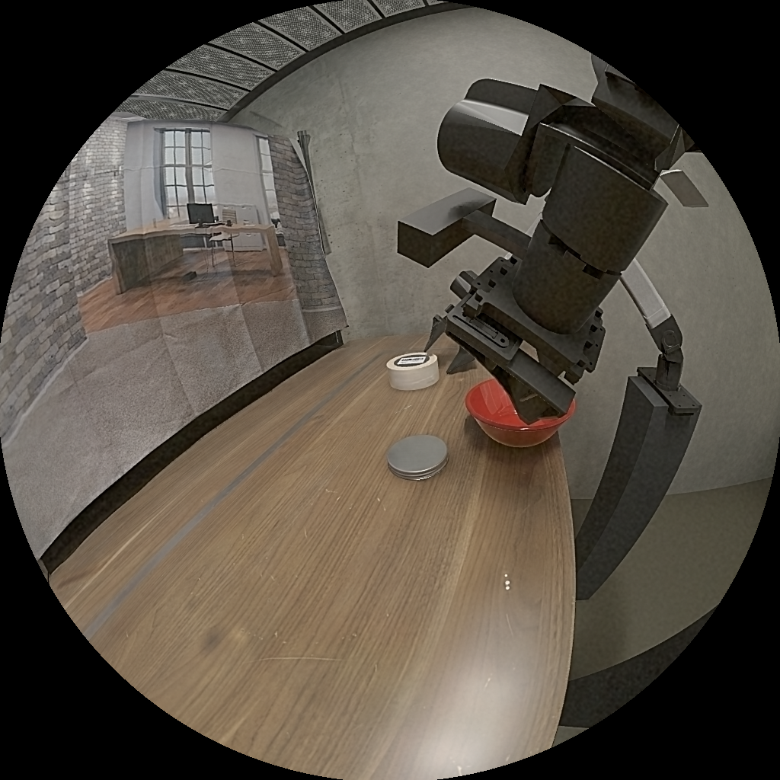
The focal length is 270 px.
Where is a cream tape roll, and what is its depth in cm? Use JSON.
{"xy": [417, 369], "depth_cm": 55.9}
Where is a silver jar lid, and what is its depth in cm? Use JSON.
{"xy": [426, 451], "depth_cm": 35.7}
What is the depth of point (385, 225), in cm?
91.5
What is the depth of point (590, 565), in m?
0.538
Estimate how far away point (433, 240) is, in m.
0.136
